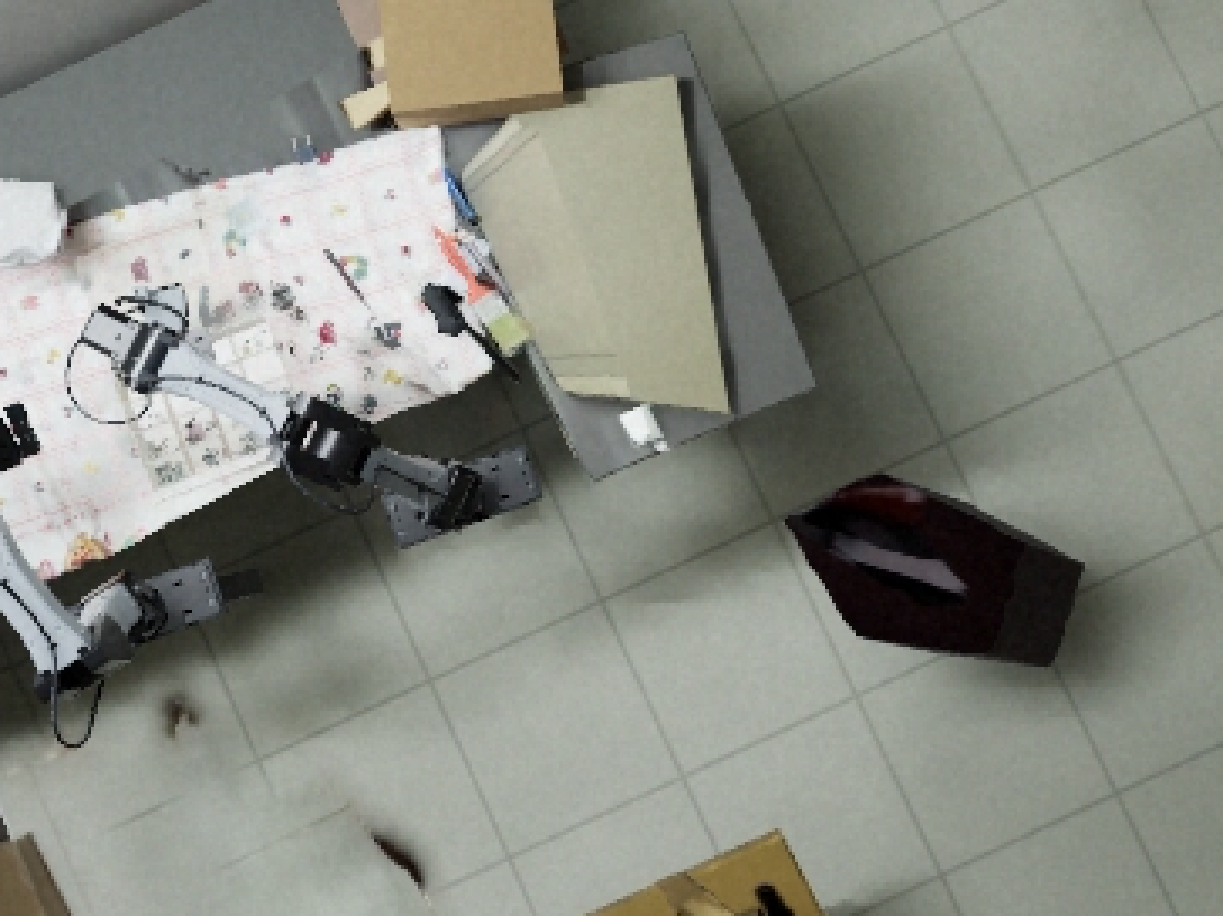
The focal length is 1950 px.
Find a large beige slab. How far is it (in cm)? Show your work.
Position in the image: (631, 244)
Edge pixels: (513, 299), (750, 208)
Span in pixels = √((750 - 513)² + (299 - 208)²) = 254 px
True span ≈ 35.1 cm
Distance = focal length × true span / span in pixels = 1950 × 35.1 / 254 = 269.5 cm
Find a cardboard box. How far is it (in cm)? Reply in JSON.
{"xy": [490, 62], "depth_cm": 259.2}
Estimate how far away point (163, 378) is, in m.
2.312
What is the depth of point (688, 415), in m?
2.670
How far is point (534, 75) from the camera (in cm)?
258.7
